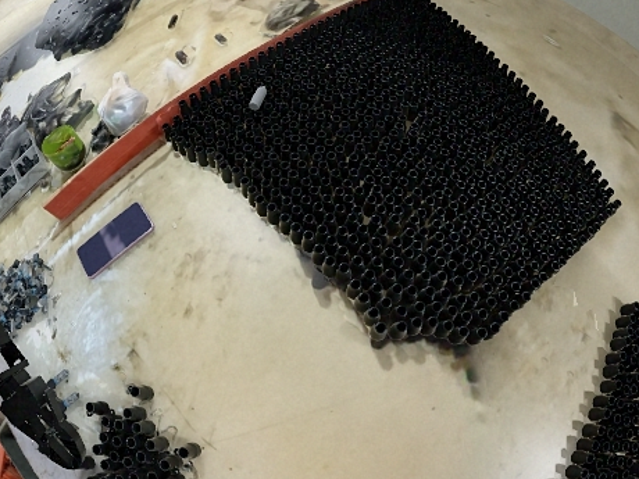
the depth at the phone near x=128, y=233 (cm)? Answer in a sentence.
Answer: The estimated depth of the phone near x=128, y=233 from the camera is 63.0 cm.
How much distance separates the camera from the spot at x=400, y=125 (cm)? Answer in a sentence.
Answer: Along the camera's viewing axis, the spot at x=400, y=125 is 68.6 cm out.
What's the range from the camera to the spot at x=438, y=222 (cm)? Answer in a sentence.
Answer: In this image, the depth of the spot at x=438, y=222 is roughly 59.5 cm.
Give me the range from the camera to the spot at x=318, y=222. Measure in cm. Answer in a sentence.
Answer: The distance from the camera to the spot at x=318, y=222 is 63.2 cm.
